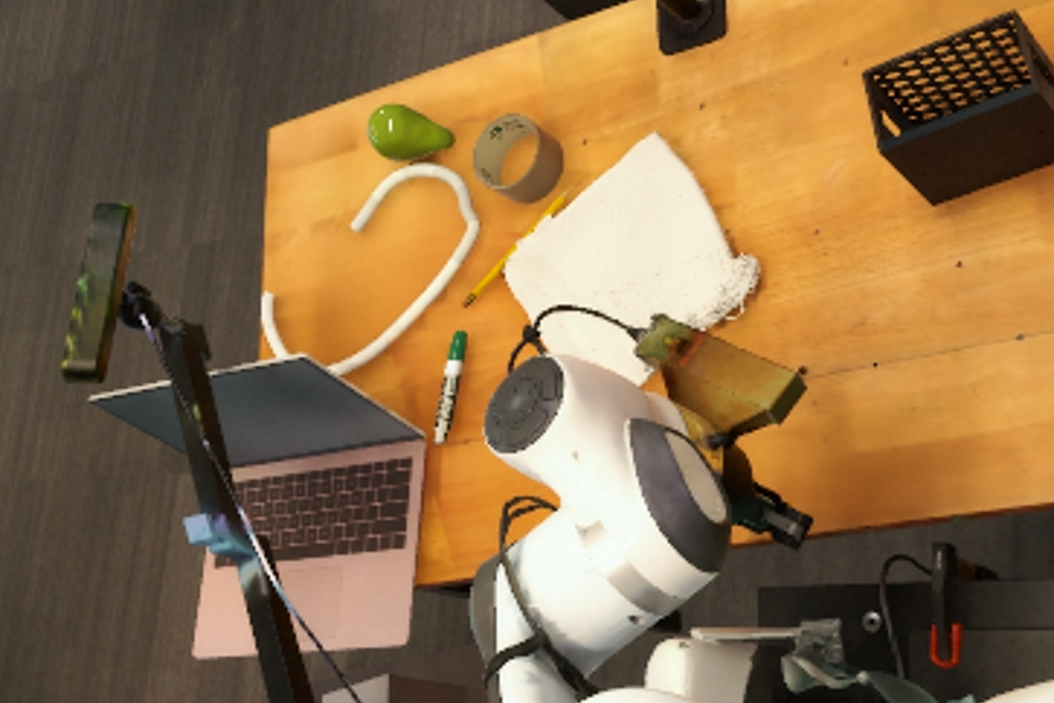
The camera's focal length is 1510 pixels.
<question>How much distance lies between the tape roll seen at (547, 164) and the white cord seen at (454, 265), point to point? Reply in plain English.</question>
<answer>In the real scene, the tape roll seen at (547, 164) and the white cord seen at (454, 265) are separated by 16 cm, point to point.</answer>
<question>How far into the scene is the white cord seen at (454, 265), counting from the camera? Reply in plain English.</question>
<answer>The white cord seen at (454, 265) sits 164 cm from the camera.</answer>
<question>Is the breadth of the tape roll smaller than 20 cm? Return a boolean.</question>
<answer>True</answer>
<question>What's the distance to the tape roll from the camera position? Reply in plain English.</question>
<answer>The tape roll is at a depth of 158 cm.</answer>
